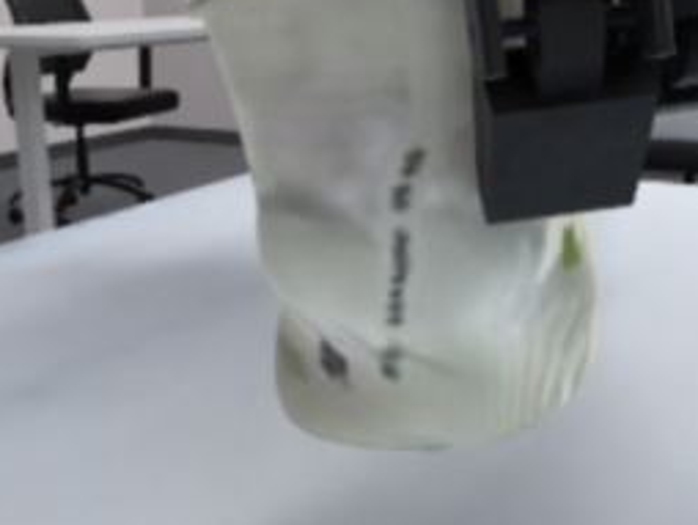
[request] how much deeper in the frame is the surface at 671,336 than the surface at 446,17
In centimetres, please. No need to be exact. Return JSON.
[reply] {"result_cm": 24}
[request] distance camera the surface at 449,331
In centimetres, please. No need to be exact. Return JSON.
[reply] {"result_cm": 15}
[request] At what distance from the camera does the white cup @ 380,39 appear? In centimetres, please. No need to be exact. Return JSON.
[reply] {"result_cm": 13}
